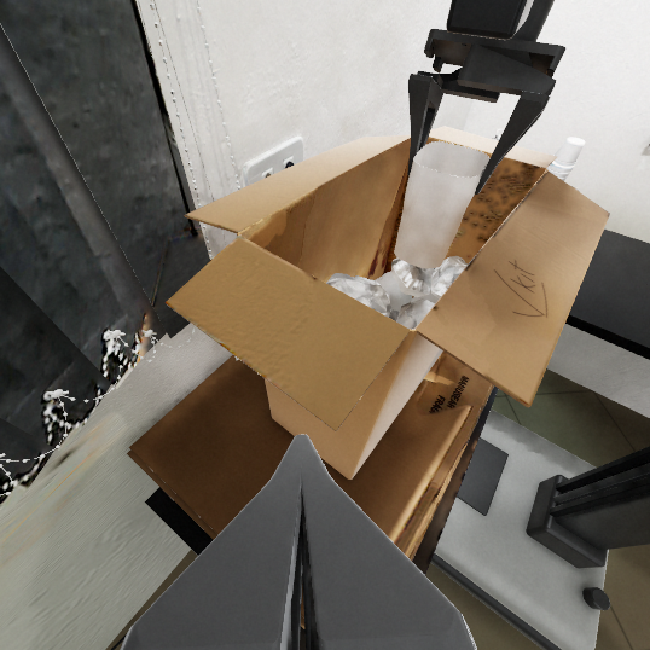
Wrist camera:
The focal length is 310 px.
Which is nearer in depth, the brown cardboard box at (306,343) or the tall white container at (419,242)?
The brown cardboard box

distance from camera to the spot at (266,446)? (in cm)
45.4cm

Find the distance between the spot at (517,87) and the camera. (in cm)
26.4cm

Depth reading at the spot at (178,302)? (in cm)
21.7cm

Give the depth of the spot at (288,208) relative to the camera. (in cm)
28.2cm

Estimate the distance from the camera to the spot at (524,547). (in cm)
73.1cm

